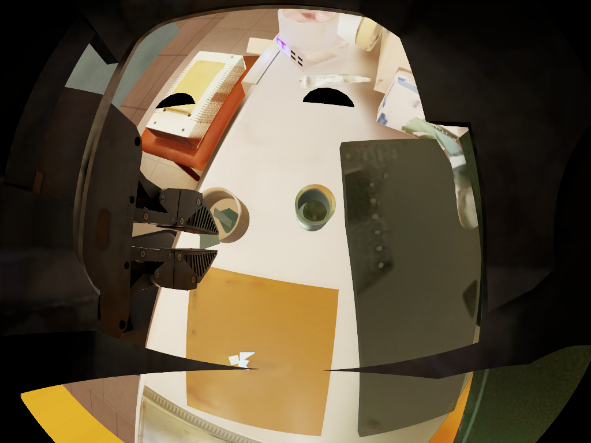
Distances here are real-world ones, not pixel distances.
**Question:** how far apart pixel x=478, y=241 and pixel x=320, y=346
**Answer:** 25.7cm.

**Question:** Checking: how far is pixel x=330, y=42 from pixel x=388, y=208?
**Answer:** 27.0cm.

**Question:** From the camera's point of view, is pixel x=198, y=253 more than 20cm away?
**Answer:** Nope.

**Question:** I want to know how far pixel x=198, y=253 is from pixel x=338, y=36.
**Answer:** 38.0cm.

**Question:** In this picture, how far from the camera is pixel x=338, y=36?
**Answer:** 28.0cm.

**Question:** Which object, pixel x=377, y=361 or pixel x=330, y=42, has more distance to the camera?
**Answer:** Pixel x=330, y=42.

